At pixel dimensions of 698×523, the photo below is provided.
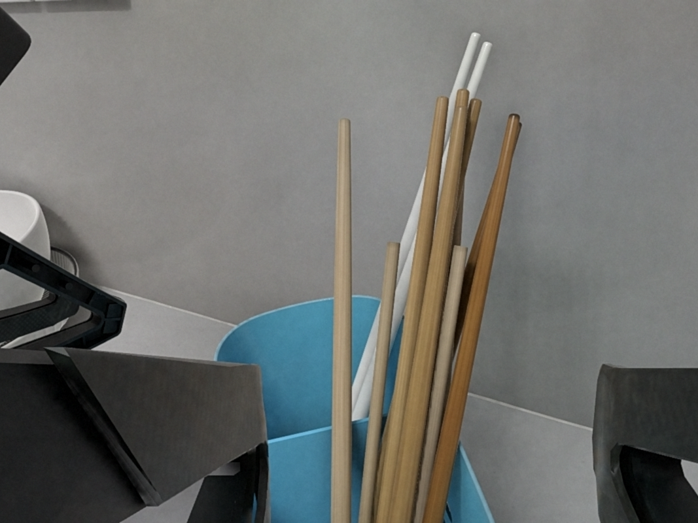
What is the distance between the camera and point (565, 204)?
0.326 m

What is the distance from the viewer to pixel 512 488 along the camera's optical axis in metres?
0.364

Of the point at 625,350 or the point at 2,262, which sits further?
the point at 625,350

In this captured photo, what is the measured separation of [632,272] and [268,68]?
22.0 centimetres

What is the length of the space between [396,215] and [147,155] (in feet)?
0.645

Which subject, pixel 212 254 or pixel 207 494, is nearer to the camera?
pixel 207 494

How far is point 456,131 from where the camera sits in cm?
22.1

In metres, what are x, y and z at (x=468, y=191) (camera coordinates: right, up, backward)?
(0.062, 0.036, -0.350)

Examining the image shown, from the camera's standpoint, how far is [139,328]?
0.539m

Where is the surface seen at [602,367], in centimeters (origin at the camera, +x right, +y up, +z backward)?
(3.2, -1.4, -8.6)

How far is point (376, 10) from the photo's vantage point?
324 millimetres

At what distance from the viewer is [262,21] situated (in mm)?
362

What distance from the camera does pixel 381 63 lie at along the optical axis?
0.338 m

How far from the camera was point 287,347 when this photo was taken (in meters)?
0.310

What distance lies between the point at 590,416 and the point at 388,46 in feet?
0.768

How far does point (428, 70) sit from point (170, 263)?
284 millimetres

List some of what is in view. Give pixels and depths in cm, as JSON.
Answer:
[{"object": "pale chopstick", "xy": [340, 365], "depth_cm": 23.9}, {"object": "plain thin chopstick", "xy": [370, 486], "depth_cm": 23.9}, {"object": "brown chopstick", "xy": [438, 513], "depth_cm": 22.5}]
